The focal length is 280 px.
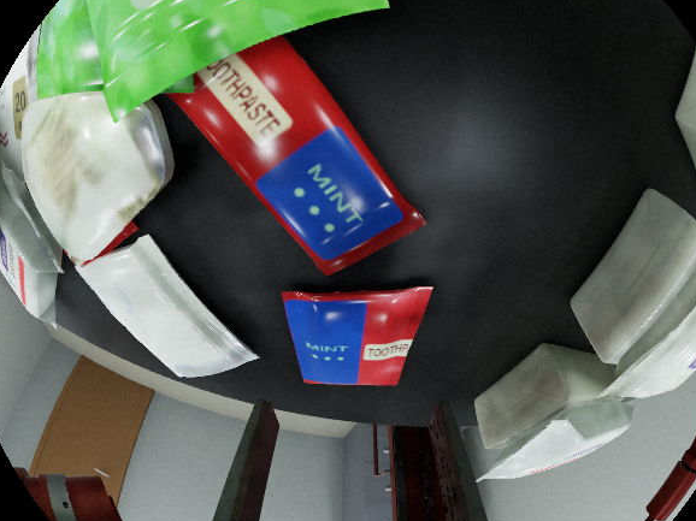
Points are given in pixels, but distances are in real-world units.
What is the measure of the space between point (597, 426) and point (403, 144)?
205mm

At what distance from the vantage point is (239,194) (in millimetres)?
101

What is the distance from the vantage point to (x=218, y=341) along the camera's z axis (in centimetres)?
14.3

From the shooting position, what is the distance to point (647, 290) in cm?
7.4

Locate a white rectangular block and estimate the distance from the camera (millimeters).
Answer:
[534, 382], 145 millimeters

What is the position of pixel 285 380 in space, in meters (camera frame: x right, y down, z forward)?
(-0.045, 0.085, 0.181)

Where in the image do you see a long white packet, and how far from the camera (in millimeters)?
(176, 323), 133 millimeters

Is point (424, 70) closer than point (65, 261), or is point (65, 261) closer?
point (424, 70)

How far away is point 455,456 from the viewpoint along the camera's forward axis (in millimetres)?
74

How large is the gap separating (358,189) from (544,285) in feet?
0.372

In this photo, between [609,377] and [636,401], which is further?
[636,401]

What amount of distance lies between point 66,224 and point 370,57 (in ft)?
0.538

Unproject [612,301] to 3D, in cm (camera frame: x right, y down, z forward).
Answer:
(13.4, 2.0, 9.4)

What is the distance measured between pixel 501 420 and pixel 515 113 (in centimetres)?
19.6

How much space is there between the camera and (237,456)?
0.249 feet

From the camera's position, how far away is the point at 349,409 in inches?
8.16

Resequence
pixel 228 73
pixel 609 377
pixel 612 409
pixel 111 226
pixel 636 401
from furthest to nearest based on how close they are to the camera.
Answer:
pixel 636 401, pixel 609 377, pixel 612 409, pixel 111 226, pixel 228 73

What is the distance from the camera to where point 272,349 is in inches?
6.24

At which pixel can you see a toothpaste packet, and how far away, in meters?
(355, 332), 0.132 meters

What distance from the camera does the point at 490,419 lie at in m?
0.168
